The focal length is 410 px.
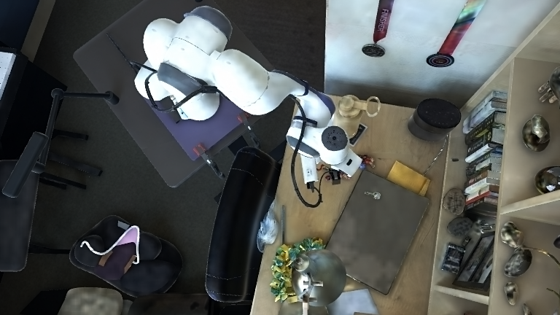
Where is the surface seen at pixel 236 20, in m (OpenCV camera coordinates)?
(-0.265, -0.839, 2.525)

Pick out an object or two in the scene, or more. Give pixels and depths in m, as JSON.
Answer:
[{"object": "book", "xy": [494, 175], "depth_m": 1.209}, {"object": "dark grey laptop", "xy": [377, 235], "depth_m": 1.399}, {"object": "backpack", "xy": [152, 261], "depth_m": 2.021}, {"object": "black speaker", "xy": [434, 117], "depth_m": 1.340}, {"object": "silver desk lamp", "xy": [329, 277], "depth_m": 1.006}]

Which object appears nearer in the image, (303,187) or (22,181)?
(22,181)

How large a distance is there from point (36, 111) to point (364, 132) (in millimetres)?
1856

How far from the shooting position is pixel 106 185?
234.9cm

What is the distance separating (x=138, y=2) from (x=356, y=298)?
2235mm

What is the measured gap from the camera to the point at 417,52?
4.349 ft

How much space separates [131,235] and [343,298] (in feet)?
3.624

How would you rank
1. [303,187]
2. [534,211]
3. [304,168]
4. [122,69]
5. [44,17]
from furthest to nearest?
[44,17], [122,69], [303,187], [304,168], [534,211]

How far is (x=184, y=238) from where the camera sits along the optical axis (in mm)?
2234

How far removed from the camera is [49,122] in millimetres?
1267

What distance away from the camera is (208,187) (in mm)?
2290

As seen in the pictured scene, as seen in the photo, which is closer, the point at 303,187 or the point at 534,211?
the point at 534,211

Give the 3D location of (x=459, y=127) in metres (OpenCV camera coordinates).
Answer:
(0.637, -0.105, 1.465)

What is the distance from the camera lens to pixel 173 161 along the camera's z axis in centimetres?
157.1

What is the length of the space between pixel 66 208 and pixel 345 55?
71.23 inches

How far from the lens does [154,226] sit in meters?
2.266

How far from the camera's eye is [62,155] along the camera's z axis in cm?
241.9
